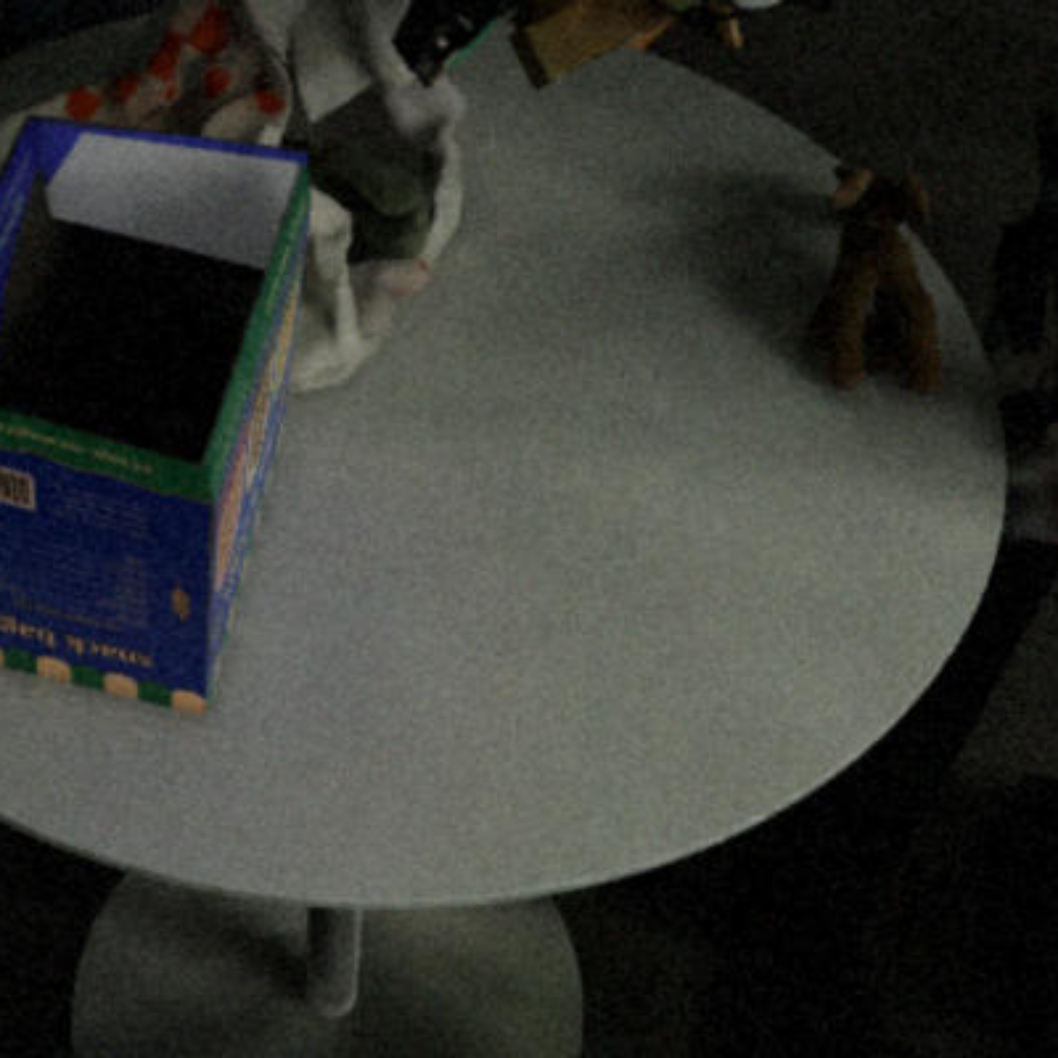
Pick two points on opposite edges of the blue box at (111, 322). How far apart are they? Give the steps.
Actual size ~ 32.6 cm
Endpoints: (26, 671), (158, 130)
Size in pixels = sqrt((158 - 26)**2 + (671 - 130)**2) = 557 px
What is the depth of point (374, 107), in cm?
138.4
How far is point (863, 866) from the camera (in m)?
1.839
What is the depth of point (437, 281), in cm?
125.5
